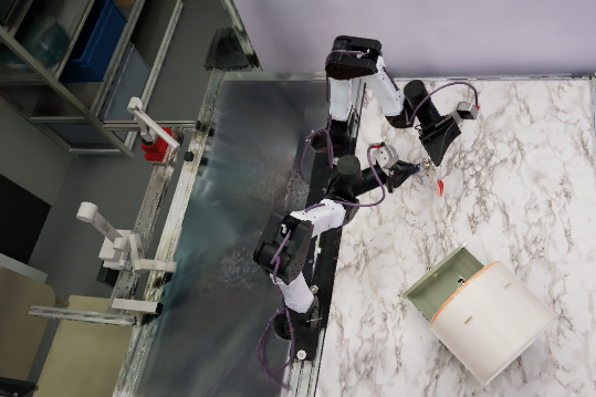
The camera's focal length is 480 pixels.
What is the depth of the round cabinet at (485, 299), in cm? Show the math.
Actual span: about 22.6 cm
Opposite edges: (441, 341), (514, 273)
Apparent span = sqrt((514 - 441)^2 + (341 - 273)^2) = 100 px
Distance = focal length * actual span / apparent span = 480 * 22.6 / 100 = 108.5 cm
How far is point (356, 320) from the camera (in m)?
1.32
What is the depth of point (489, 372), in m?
1.01
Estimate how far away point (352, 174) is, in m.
1.13
